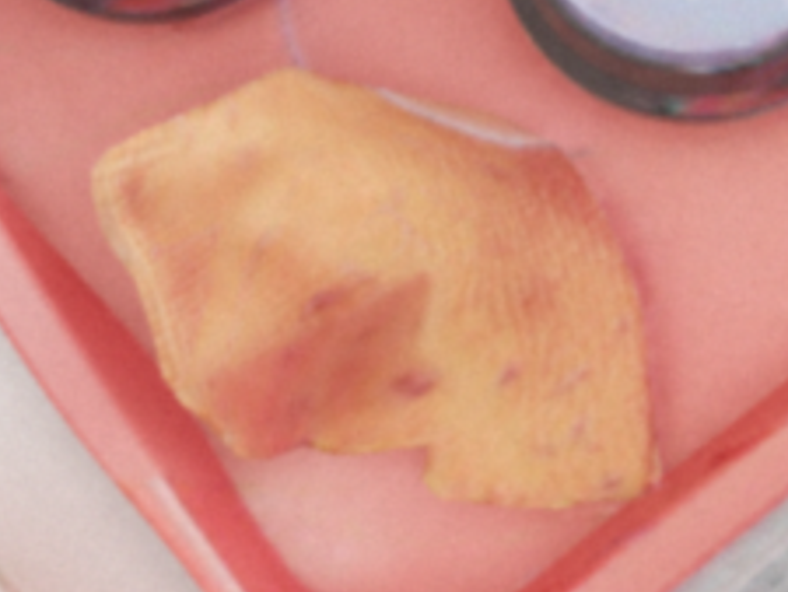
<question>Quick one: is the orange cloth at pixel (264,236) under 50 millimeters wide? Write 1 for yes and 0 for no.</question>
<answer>0</answer>
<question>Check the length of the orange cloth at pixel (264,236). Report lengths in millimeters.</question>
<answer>Around 114 millimeters, longest side.</answer>
